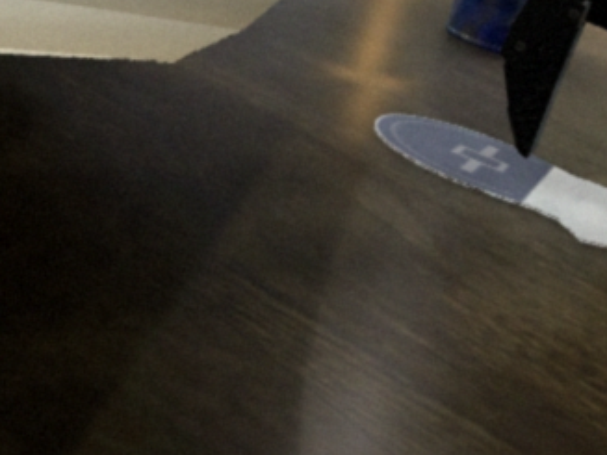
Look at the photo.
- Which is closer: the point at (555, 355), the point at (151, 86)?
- the point at (555, 355)
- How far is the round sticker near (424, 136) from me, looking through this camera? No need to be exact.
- 60 centimeters
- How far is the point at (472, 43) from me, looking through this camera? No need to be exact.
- 89 centimeters
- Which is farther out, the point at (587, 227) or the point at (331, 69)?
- the point at (331, 69)
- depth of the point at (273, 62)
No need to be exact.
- 66 centimeters
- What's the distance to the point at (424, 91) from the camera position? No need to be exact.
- 70 centimeters
